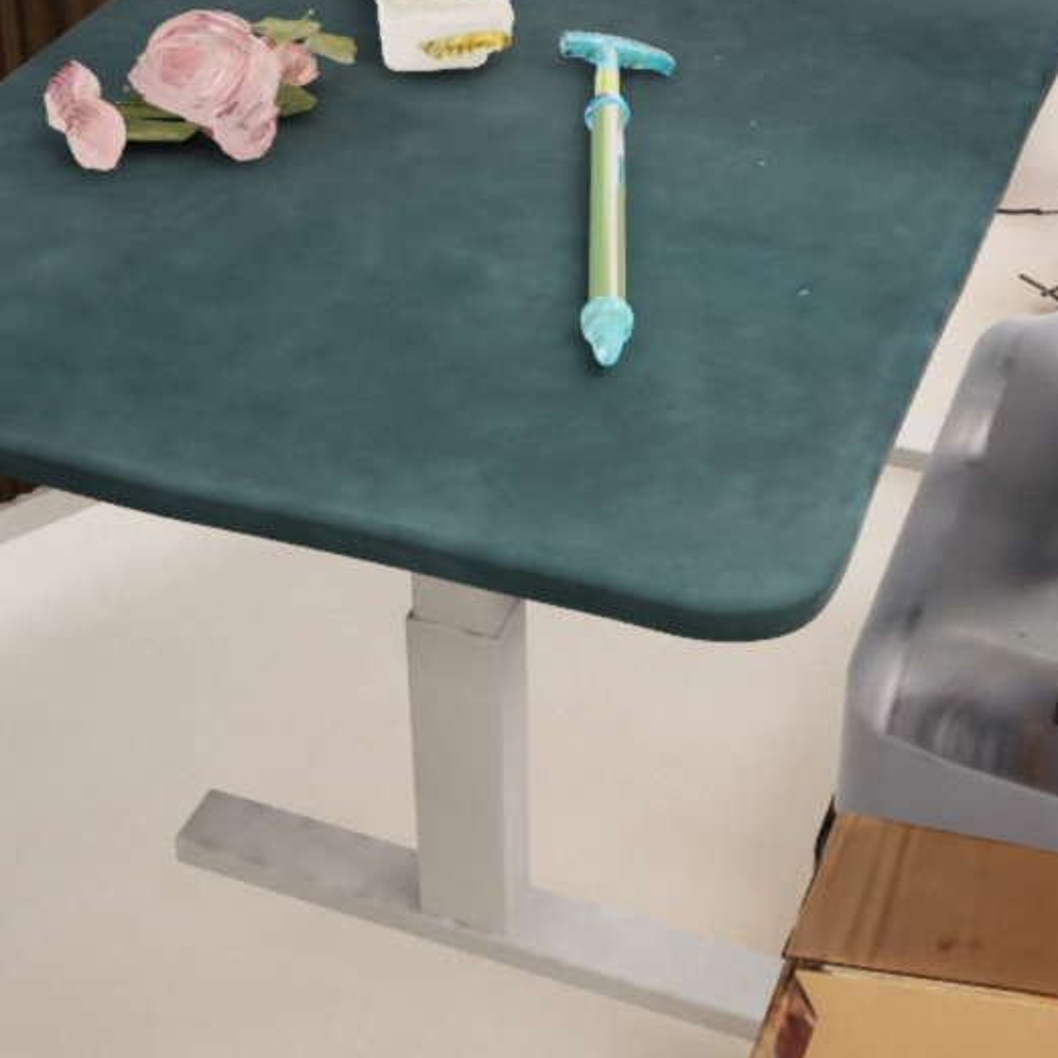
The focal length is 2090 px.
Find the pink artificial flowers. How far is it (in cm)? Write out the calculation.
Position in the image: (214, 53)
Edge pixels: (196, 10), (205, 133)
Apparent span = √((205 − 196)² + (133 − 10)²) = 123 px
Physical span ≈ 8.9 cm
Depth = focal length × physical span / apparent span = 2090 × 8.9 / 123 = 151.2 cm
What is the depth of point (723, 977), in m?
1.732
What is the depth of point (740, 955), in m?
1.752
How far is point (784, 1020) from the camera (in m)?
1.270
